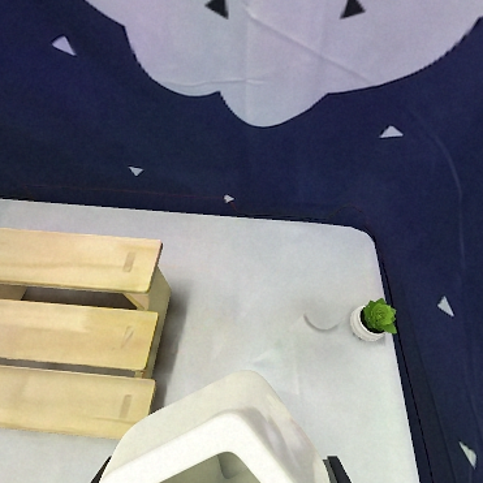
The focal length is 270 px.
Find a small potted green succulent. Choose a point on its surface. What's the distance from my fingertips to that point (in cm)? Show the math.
Where the fingertips would meet: pixel (224, 460), depth ≈ 12.4 cm
Small potted green succulent: pixel (374, 313), depth ≈ 39.1 cm
Forward = object depth − fingertip depth = 39.1 − 12.4 = 26.7 cm
Right of the fingertips ≈ 19.8 cm
Down from the fingertips ≈ 1.0 cm
Total distance = √(forward² + right² + down²) = √(26.7² + 19.8² + 1.0²) = 33.3 cm
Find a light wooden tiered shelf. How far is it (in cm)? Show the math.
Pixel: (126, 267)
Edge pixels: (13, 429), (28, 230)
Size in pixels = √((28 − 13)² + (429 − 230)²) = 200 px
Physical size ≈ 23.7 cm
Distance from the camera = focal length × physical size ÷ size in pixels = 270 × 23.7 ÷ 200 = 32.0 cm
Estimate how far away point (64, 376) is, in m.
0.351
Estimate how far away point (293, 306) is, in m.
0.459
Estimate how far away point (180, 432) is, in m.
0.067
